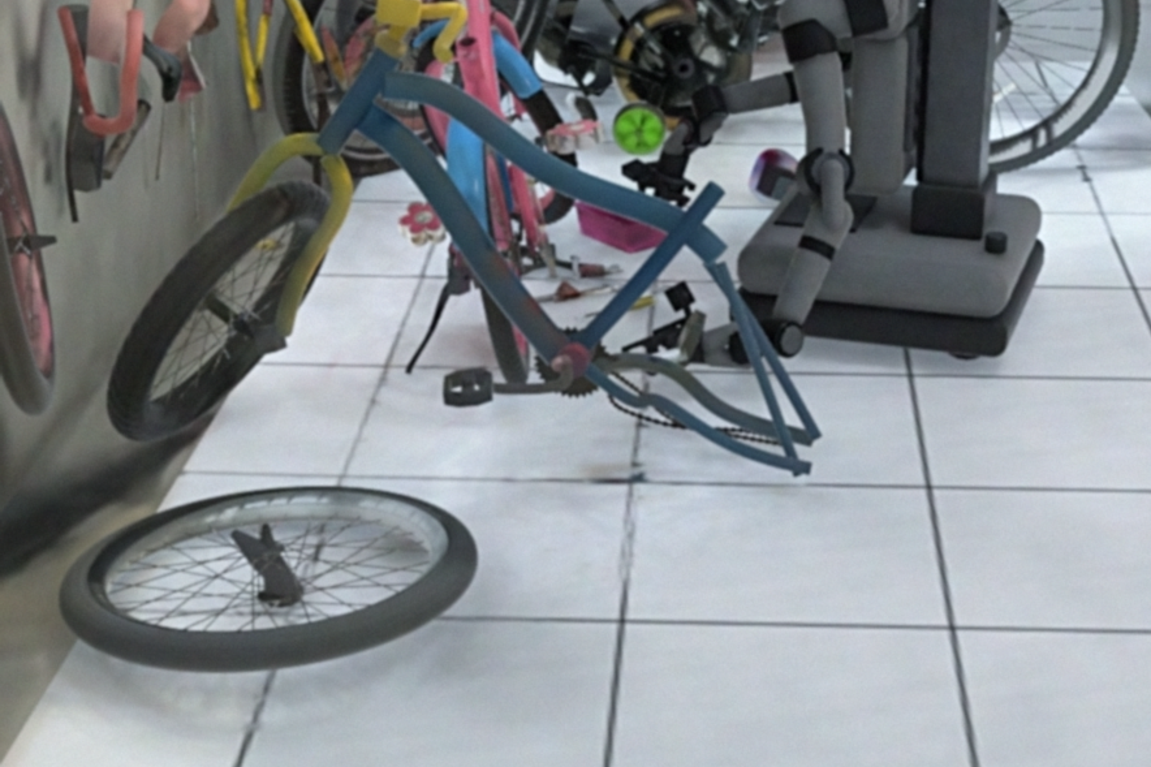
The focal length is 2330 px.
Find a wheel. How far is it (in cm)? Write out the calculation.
Position in the image: (190, 522)
Opposite edges: (58, 605), (477, 553)
Size in the image = √((477 - 58)² + (605 - 553)²) = 422 px
Real size ≈ 55.7 cm
Distance = focal length × real size / size in the image = 2330 × 55.7 / 422 = 307.5 cm
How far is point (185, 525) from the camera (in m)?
3.35
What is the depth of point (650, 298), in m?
4.26
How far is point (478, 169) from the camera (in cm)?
364.8
